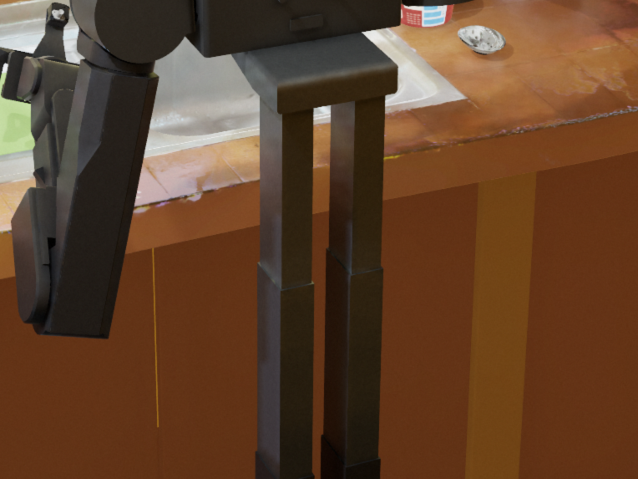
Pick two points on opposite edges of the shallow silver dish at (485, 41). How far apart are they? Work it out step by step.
True size ≈ 7.4 cm
Edge pixels: (457, 32), (503, 47)
Size in the image = √((503 - 457)² + (47 - 32)²) = 48 px
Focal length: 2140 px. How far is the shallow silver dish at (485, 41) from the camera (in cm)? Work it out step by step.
Distance = focal length · true size / size in the image = 2140 · 7.4 / 48 = 329.9 cm
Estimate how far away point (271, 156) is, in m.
2.57
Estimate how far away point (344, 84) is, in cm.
252.6
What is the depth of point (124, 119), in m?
2.52
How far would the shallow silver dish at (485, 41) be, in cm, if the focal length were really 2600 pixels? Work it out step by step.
Distance = focal length · true size / size in the image = 2600 · 7.4 / 48 = 400.8 cm
